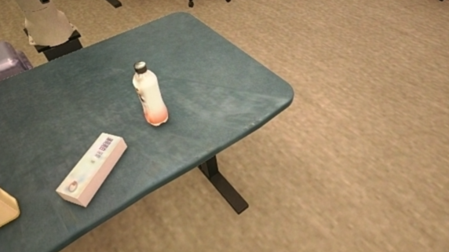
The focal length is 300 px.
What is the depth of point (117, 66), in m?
1.102
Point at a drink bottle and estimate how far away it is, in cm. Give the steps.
Location: (154, 109)
Endpoints: (141, 101), (160, 94)
Apparent size = sqrt((160 - 141)**2 + (101 - 94)**2) = 20 px
Physical size ~ 5.5 cm
Distance from the camera = focal length * physical size / apparent size = 300 * 5.5 / 20 = 82.5 cm
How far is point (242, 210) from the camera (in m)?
1.492
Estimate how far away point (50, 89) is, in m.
1.025
